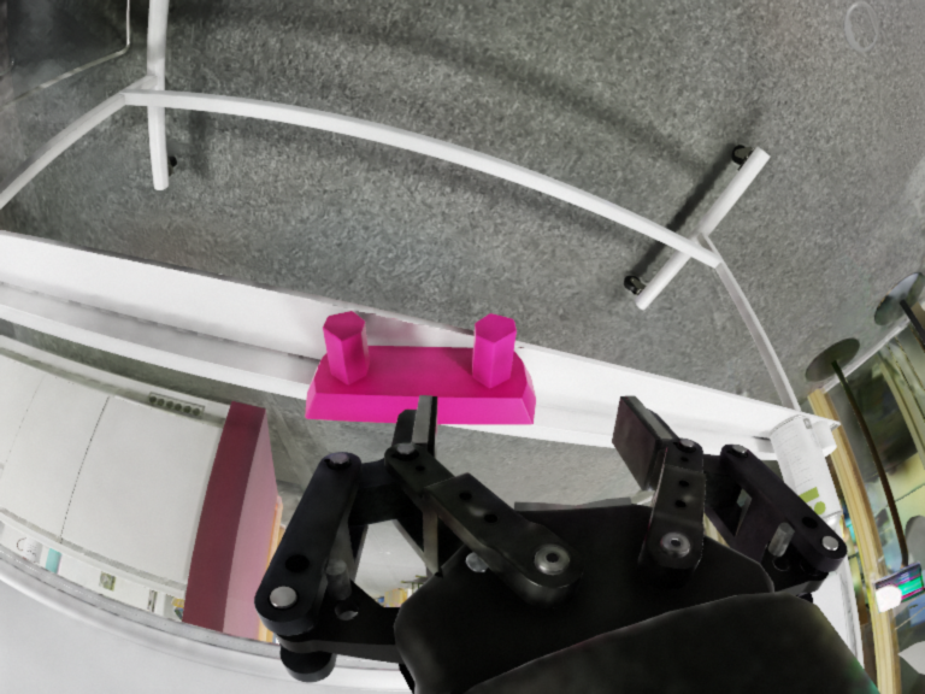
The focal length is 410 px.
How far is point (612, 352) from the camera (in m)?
1.38
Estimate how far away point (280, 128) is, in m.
0.75
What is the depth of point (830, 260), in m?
0.99
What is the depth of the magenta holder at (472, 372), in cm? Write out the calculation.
Real size ≈ 14.0 cm
Edges: (318, 366), (527, 370)
Size in the image = √((527 - 318)² + (370 - 366)²) = 209 px
Depth = focal length × real size / size in the image = 410 × 14.0 / 209 = 27.5 cm
